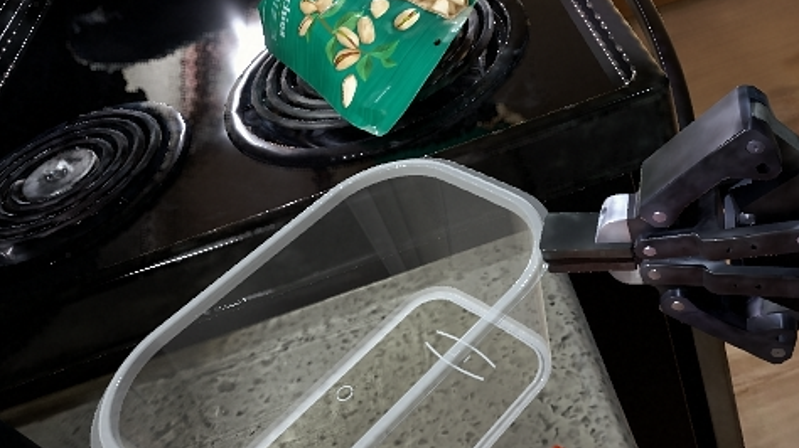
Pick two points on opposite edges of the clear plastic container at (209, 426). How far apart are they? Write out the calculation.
Real size ~ 17.2 cm
Edges: (153, 330), (547, 330)
Apparent size = 547 - 153 = 394 px
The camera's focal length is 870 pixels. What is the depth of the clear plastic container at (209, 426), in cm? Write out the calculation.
Depth = focal length * real size / apparent size = 870 * 17.2 / 394 = 38.0 cm
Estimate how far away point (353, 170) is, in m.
0.55
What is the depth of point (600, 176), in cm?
52.7
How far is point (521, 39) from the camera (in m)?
0.61
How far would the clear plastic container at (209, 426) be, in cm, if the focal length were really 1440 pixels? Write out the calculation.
Depth = focal length * real size / apparent size = 1440 * 17.2 / 394 = 62.9 cm
